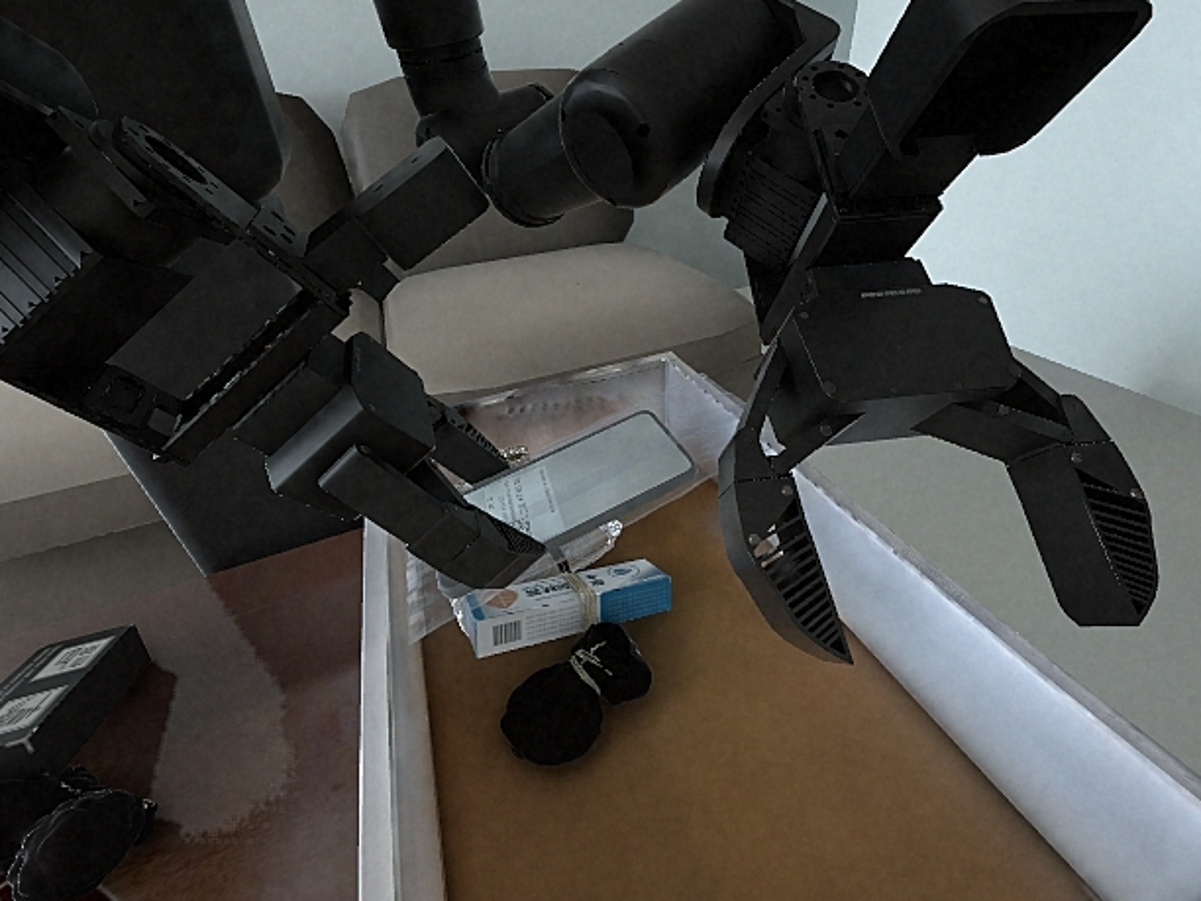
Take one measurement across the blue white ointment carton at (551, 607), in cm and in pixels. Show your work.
Real span ≈ 15.0 cm
Endpoints: (467, 629), (671, 577)
Span in the image = √((671 − 467)² + (629 − 577)²) = 211 px
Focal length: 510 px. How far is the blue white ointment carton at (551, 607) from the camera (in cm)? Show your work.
Distance = focal length × real span / span in the image = 510 × 15.0 / 211 = 36.3 cm
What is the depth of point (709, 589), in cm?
42.4
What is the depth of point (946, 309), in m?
0.198
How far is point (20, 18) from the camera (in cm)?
29.5
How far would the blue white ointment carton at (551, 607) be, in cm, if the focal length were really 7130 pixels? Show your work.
Distance = focal length × real span / span in the image = 7130 × 15.0 / 211 = 506.9 cm
